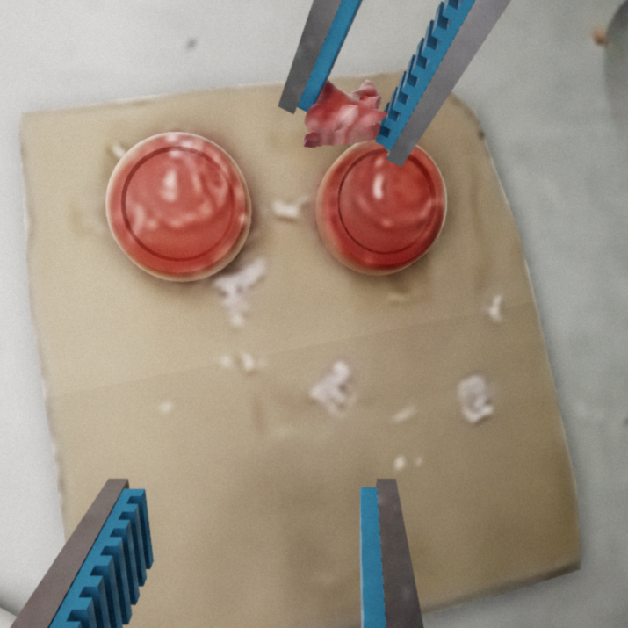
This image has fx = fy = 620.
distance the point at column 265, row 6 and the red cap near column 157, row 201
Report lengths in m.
About 0.080 m
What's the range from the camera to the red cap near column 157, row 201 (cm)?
About 17.2 cm
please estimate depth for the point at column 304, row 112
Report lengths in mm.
About 195 mm
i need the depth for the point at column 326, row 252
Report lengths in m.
About 0.192 m
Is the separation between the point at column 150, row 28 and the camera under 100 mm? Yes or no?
No
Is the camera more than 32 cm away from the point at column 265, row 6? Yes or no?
No
